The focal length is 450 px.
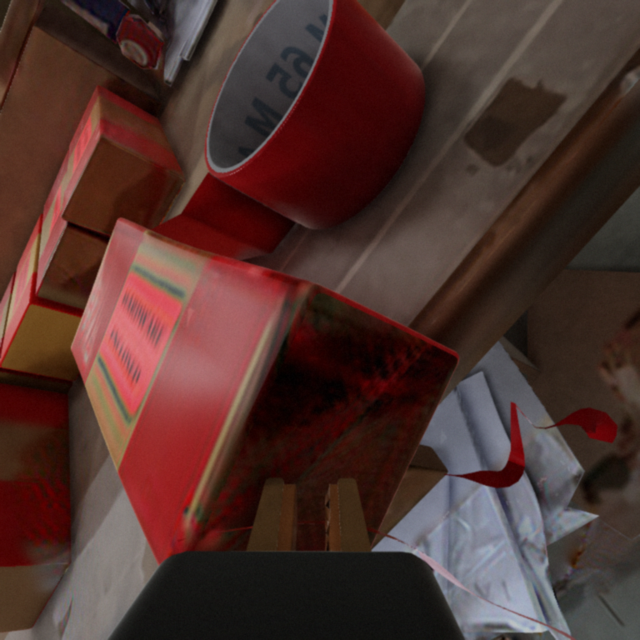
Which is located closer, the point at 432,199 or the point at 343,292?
the point at 432,199

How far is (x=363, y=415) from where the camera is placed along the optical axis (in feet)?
0.411

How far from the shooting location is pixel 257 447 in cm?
10.6

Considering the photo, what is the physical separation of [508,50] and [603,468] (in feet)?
2.599

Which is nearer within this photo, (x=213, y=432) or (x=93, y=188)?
(x=213, y=432)

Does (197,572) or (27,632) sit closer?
(197,572)

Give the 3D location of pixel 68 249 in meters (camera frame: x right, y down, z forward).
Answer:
(-0.215, -0.060, 0.388)

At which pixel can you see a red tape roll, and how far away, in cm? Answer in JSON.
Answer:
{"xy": [316, 137], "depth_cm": 16.7}

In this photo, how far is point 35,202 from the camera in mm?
534

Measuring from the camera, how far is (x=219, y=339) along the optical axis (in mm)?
125

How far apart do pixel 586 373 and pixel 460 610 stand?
0.543 meters

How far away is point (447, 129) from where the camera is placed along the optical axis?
175 millimetres

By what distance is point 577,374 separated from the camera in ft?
2.703

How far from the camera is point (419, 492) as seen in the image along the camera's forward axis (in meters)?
0.257

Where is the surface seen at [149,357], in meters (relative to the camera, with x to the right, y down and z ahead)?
(-0.060, 0.013, 0.159)

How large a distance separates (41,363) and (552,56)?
46.5 centimetres

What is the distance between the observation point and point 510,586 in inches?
15.71

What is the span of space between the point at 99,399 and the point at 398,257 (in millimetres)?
134

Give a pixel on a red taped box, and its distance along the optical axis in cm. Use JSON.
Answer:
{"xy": [121, 172], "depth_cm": 36.1}
